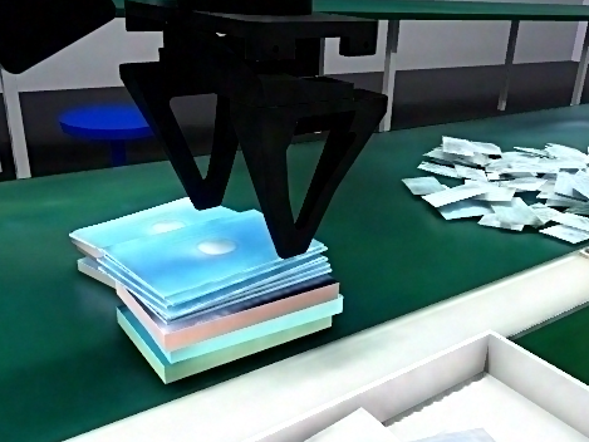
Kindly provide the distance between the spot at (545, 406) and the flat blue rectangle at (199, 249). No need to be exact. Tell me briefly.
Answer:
Just about 17 centimeters.
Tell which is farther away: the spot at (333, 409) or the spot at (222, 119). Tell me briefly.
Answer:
The spot at (222, 119), it's more distant.
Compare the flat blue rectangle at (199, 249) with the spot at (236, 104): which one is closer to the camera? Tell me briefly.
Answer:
Looks like the spot at (236, 104).
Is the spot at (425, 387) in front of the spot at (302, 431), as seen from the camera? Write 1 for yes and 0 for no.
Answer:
0
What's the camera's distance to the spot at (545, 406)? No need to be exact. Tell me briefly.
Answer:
Estimated at 23 centimeters.
